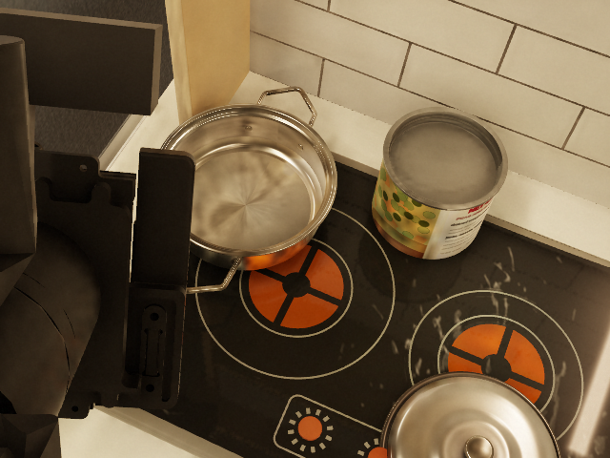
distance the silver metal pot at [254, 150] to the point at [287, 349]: 128mm
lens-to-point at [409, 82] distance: 478mm
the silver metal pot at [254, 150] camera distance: 492mm
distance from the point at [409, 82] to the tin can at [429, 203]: 95mm
